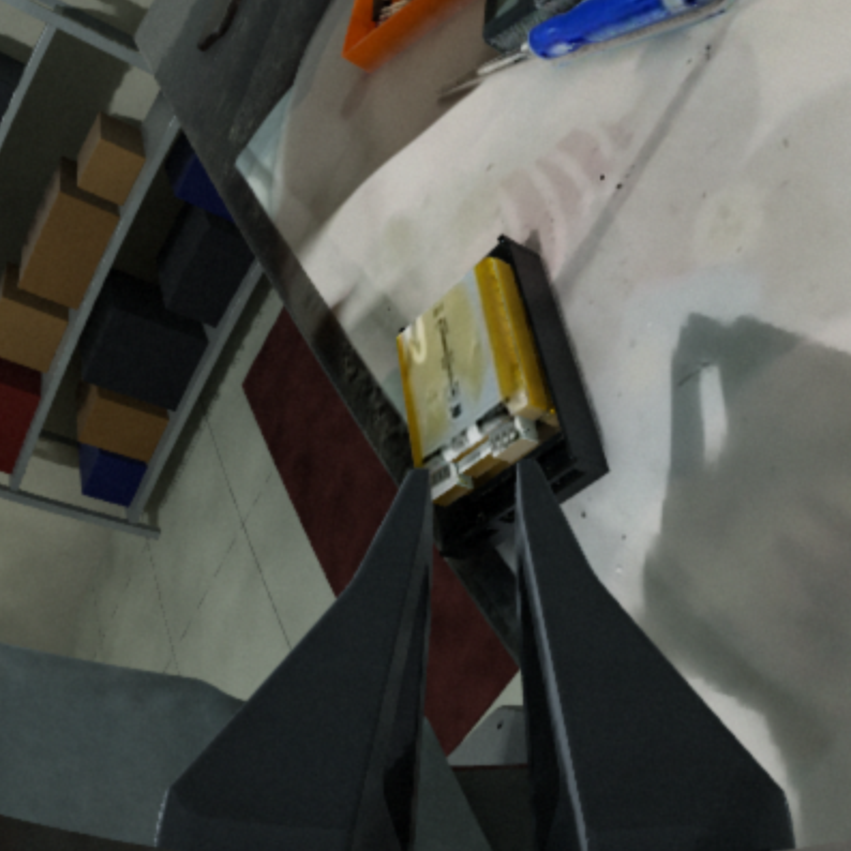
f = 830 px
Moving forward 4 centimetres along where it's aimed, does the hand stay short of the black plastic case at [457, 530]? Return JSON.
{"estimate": true}
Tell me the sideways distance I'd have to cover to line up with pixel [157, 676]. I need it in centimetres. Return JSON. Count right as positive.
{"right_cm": -14.0}
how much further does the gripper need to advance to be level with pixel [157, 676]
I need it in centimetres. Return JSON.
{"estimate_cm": 6.3}
